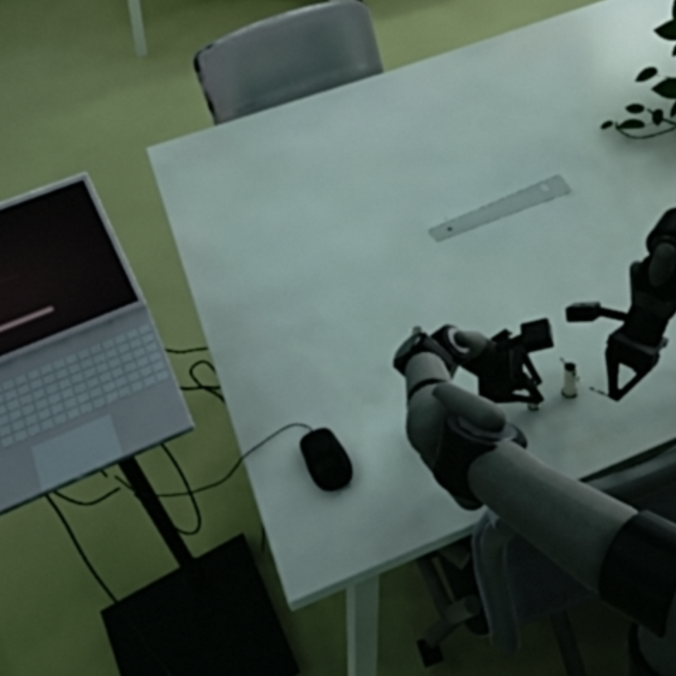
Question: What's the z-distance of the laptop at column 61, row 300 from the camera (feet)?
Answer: 4.3 feet

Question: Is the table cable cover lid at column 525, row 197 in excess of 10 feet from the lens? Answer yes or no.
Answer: No

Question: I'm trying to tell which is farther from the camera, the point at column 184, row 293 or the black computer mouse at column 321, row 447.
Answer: The point at column 184, row 293

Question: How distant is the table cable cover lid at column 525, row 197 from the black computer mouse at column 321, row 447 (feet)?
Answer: 2.2 feet

